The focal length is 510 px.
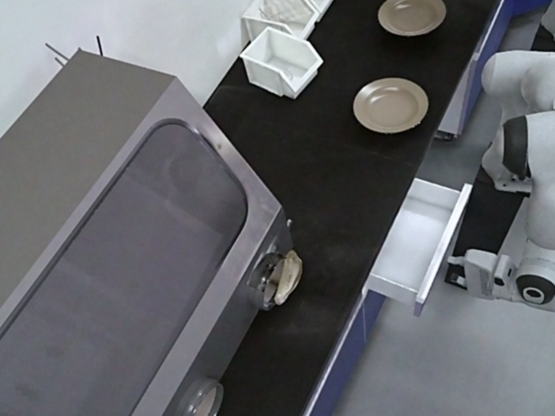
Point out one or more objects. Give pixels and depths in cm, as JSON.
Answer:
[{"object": "white bin", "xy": [287, 55], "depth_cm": 183.4}, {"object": "beige circular plate", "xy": [411, 105], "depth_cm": 162.6}]

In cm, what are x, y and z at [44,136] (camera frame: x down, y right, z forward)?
(-13.6, -44.8, 98.1)

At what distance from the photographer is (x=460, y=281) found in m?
1.434

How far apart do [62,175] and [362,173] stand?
2.978 ft

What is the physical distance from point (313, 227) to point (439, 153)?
1.226 metres

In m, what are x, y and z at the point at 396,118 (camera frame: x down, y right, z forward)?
(-0.275, 0.364, 1.614)

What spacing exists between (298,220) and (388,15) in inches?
33.37

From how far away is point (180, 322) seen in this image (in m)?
1.054

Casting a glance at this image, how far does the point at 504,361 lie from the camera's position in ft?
6.333

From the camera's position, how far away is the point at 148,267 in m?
0.987

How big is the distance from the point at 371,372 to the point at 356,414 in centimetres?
17.4

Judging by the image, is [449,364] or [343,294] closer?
[343,294]

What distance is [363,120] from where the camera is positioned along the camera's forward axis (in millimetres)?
1604

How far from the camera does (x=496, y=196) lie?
5.032 feet

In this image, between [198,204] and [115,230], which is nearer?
[115,230]

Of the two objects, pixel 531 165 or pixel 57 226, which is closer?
pixel 57 226

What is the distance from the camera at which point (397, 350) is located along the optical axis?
2.012 m

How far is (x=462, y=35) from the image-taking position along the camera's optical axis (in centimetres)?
179.3
